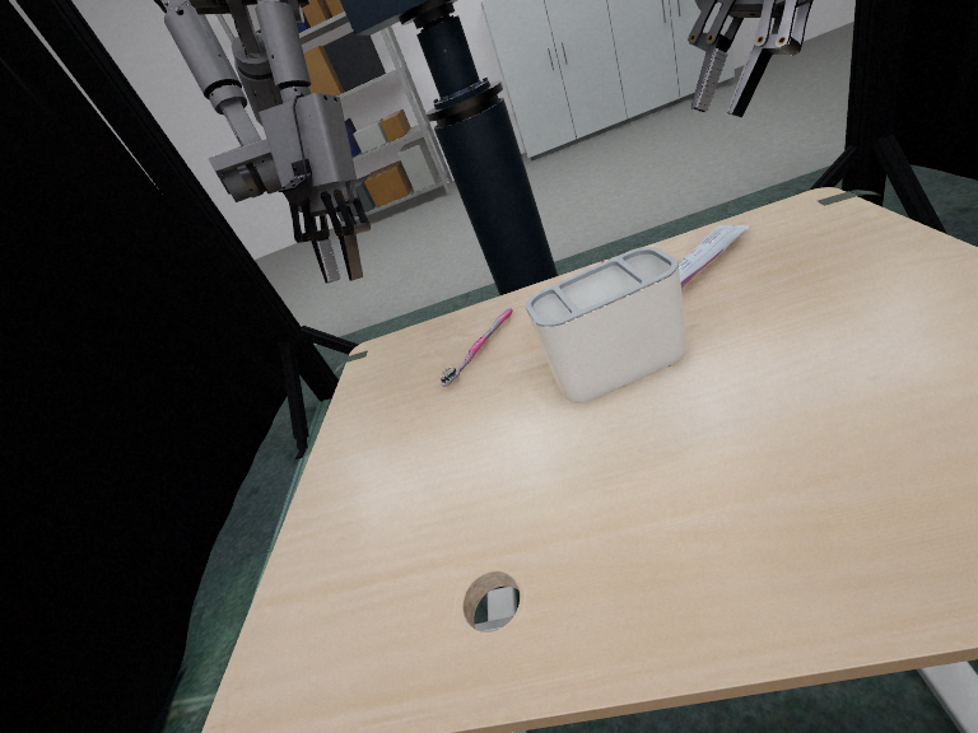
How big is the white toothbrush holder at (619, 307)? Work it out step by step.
True span ≈ 14.9 cm
Edges: (544, 353), (682, 295)
Span in the image = √((682 − 544)² + (353 − 295)²) = 150 px
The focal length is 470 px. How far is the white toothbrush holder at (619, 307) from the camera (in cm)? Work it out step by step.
Depth = focal length × true span ÷ span in the image = 470 × 14.9 ÷ 150 = 46.7 cm
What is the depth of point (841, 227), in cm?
60.1
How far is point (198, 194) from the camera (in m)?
1.453
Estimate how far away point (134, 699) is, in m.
1.059
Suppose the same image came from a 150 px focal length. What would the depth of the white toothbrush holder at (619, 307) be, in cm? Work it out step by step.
Depth = focal length × true span ÷ span in the image = 150 × 14.9 ÷ 150 = 14.9 cm
